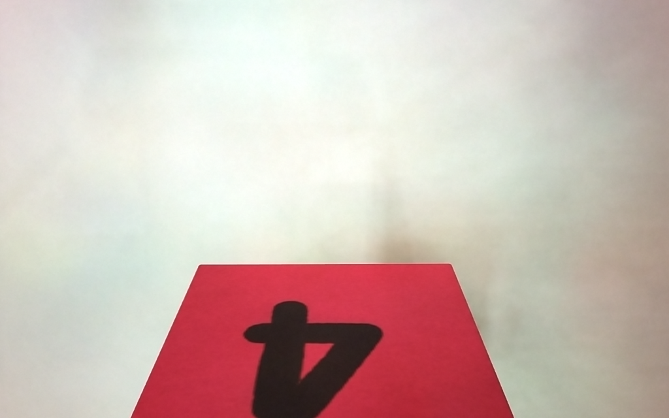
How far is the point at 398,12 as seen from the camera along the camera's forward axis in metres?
0.180

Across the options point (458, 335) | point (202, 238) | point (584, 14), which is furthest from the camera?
point (202, 238)

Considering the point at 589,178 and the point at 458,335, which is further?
the point at 589,178

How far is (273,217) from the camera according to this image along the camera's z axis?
0.204 metres

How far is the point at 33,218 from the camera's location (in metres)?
0.203

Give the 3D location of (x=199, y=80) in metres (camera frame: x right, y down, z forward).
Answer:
(-0.041, -0.039, 0.187)

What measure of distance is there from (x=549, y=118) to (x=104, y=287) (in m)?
0.158

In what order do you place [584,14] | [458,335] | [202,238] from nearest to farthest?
1. [458,335]
2. [584,14]
3. [202,238]

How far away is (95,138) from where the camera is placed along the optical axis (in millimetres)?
194

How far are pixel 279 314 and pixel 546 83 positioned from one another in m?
0.125

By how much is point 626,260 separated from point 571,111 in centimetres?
5.7

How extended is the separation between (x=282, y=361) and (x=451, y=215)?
0.122 meters

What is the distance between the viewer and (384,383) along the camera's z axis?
8.7 cm

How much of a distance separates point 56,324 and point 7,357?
24 millimetres

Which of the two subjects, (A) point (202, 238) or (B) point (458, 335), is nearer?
(B) point (458, 335)

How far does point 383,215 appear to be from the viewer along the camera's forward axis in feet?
0.667

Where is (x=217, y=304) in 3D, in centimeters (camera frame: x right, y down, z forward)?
(-2.1, 1.7, 10.8)

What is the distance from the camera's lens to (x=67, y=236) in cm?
20.6

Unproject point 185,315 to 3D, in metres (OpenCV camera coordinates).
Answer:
(-0.025, 0.018, 0.105)

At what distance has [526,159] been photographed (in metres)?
0.197

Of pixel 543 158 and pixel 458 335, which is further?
pixel 543 158

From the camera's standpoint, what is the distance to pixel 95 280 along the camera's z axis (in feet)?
0.694

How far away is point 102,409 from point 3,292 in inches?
2.23
